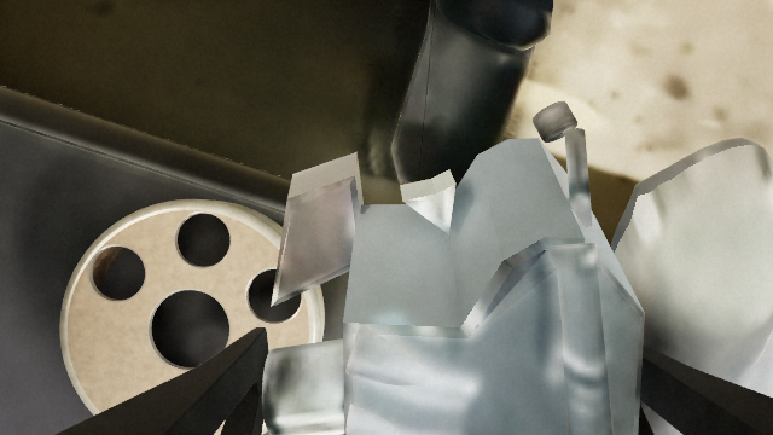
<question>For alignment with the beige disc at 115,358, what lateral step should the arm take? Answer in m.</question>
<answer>left by 0.119</answer>
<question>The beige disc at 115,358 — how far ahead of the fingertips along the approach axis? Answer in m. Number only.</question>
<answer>0.069</answer>
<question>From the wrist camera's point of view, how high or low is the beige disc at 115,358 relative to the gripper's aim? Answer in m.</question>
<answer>down by 0.058</answer>
